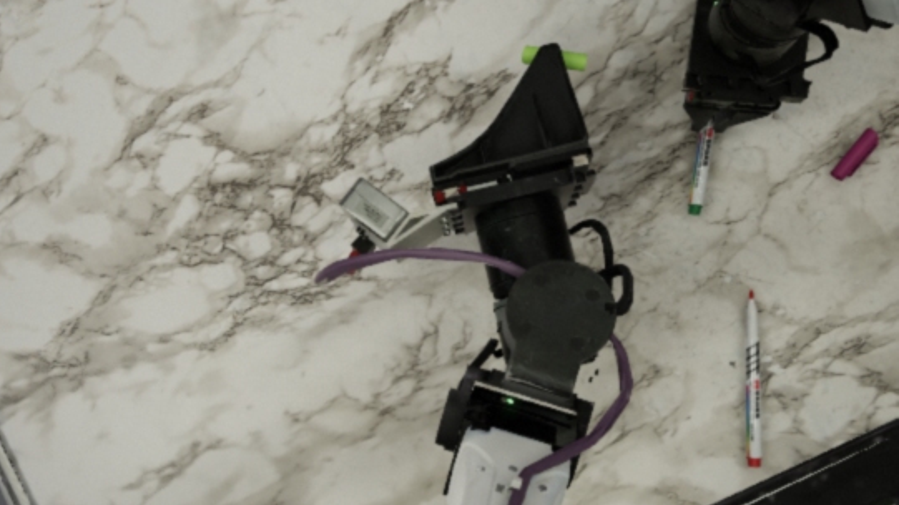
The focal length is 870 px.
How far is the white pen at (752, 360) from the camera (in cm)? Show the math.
Physical span ≈ 13.5 cm
Endpoints: (751, 290), (754, 466)
Apparent span = √((754 − 751)² + (466 − 290)²) = 176 px
Distance = focal length × physical span / apparent span = 870 × 13.5 / 176 = 66.7 cm
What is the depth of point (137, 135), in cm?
76.8
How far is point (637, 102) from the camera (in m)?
0.69
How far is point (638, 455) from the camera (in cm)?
69.3
